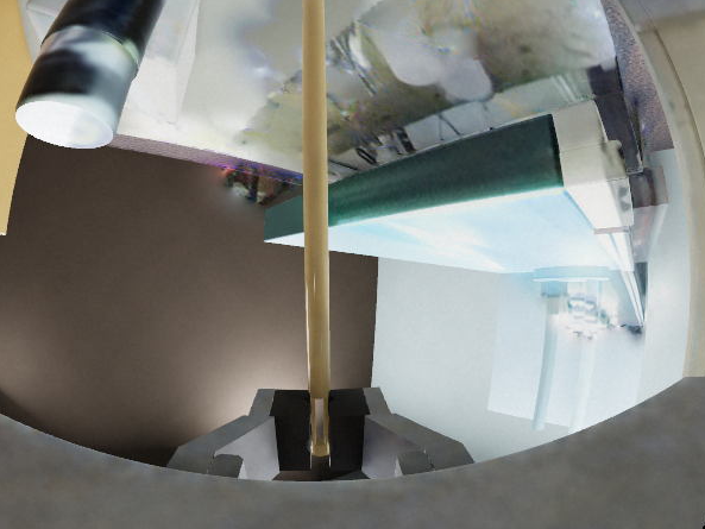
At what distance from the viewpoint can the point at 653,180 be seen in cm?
33.8

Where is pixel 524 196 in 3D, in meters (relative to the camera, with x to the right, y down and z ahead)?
(0.177, -0.067, 0.295)

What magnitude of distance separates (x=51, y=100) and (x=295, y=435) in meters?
0.175

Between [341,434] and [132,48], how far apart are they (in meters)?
0.208

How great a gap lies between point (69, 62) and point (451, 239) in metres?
0.606

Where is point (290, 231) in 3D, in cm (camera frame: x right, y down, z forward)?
(-12.3, -6.7, 63.6)

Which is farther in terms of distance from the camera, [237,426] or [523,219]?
[523,219]

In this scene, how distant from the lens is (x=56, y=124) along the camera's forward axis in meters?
0.110

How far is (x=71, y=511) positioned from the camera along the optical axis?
2.0cm

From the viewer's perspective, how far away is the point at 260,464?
0.206ft

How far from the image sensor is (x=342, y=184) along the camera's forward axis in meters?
0.514

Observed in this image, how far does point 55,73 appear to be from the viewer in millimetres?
88

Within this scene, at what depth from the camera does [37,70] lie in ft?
0.276

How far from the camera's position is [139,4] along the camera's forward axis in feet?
0.378

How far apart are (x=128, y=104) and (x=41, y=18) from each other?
0.520 feet

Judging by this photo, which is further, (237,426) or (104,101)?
(104,101)

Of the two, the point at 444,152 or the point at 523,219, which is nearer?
the point at 444,152
